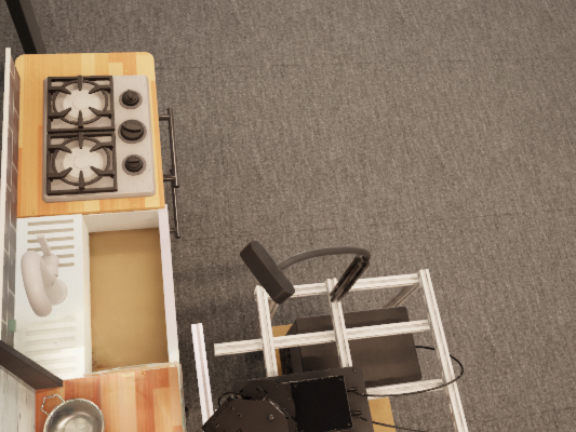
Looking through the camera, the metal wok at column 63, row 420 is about 105.3 centimeters away.
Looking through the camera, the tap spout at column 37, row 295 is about 92.7 centimeters away.
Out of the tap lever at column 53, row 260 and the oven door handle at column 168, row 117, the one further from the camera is the oven door handle.
